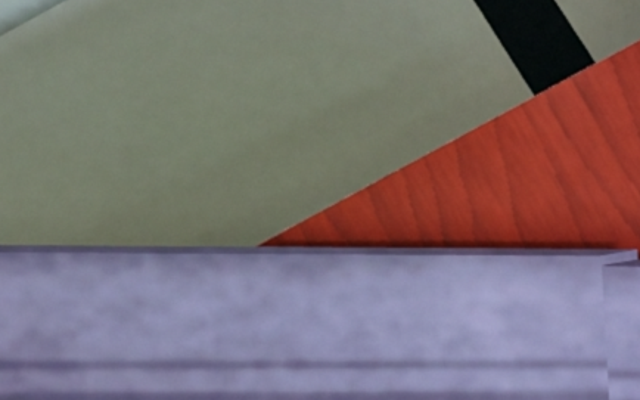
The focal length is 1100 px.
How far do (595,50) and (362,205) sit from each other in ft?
0.472

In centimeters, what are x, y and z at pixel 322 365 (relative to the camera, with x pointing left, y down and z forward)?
(0.0, 2.0, 13.4)

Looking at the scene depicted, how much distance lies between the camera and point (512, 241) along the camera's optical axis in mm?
146

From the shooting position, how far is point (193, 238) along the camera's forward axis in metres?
0.244

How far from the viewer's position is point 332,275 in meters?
0.136

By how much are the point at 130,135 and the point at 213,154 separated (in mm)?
19

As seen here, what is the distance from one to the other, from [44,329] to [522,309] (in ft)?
0.194

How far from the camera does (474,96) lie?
26.2 centimetres

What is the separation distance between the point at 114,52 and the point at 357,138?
0.059 metres

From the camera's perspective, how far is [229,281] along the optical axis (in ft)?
0.439

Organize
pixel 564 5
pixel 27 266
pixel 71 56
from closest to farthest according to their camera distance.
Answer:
pixel 27 266
pixel 71 56
pixel 564 5

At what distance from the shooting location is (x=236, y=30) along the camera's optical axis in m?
0.256

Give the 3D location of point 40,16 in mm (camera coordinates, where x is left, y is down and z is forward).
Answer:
(64, -42, 249)

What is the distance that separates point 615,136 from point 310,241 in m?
0.044

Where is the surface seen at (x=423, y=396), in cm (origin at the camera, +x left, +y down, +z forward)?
(-1.3, 2.4, 13.5)

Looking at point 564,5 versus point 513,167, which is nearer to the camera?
point 513,167

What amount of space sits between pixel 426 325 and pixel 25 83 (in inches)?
5.56

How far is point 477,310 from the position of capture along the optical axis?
13.8 cm

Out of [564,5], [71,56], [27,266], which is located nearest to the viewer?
[27,266]

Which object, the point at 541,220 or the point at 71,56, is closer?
the point at 541,220

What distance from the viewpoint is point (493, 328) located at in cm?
13.8

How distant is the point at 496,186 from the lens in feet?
0.482
